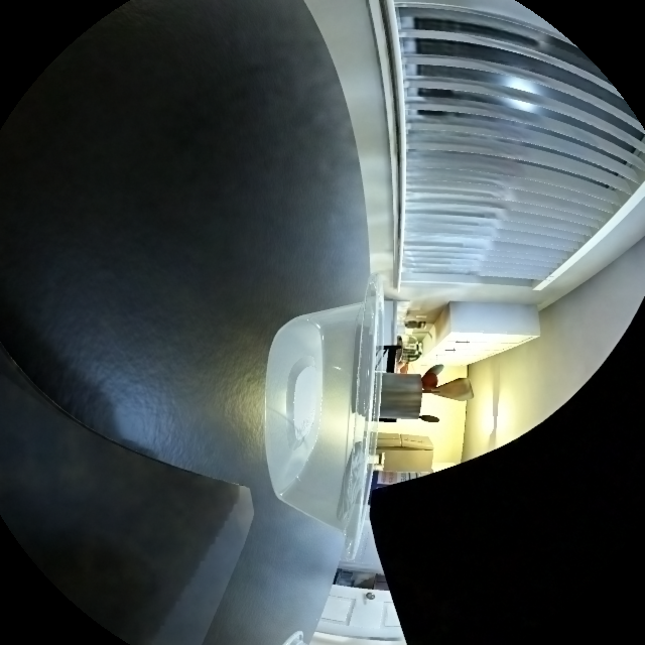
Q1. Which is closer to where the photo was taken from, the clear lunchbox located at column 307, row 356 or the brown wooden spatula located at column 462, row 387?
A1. the clear lunchbox

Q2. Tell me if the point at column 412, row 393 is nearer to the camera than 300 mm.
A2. no

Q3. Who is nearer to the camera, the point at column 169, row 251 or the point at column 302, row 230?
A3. the point at column 169, row 251

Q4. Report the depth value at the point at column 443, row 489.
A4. 26 mm

